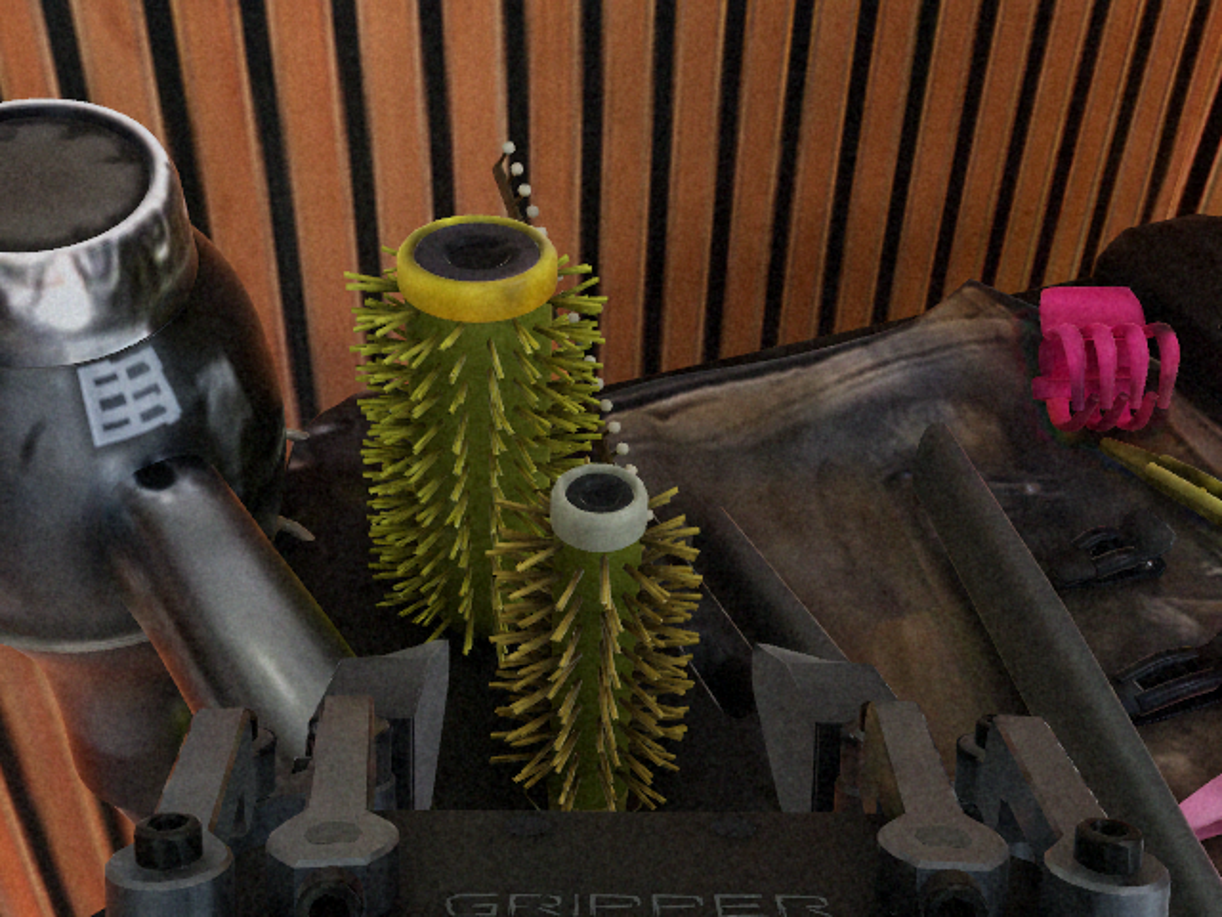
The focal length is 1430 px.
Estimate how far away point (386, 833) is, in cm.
12.1
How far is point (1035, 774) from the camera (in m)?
0.138
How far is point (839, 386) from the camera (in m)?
0.444
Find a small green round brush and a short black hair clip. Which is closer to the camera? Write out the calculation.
Small green round brush: pixel (590, 619), depth: about 26.8 cm
Short black hair clip: pixel (1106, 560), depth: about 39.4 cm
Compare the depths: 26.8 < 39.4
Closer: small green round brush
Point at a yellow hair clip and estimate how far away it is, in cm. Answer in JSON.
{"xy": [1203, 491], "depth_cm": 42.6}
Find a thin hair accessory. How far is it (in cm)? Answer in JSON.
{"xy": [510, 148], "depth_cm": 35.7}
